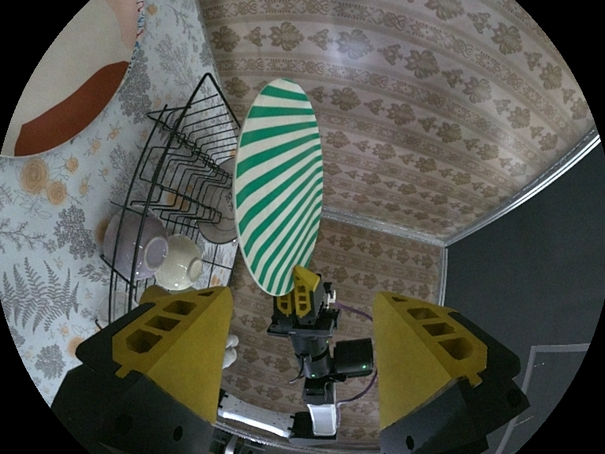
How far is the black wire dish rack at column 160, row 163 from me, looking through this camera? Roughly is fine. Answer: 0.20 metres
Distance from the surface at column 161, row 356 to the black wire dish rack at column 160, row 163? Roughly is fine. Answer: 0.23 metres
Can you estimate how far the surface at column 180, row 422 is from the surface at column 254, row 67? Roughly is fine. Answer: 0.55 metres
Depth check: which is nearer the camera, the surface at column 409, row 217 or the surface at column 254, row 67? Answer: the surface at column 254, row 67
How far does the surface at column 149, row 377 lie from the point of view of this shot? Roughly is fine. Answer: 0.03 metres
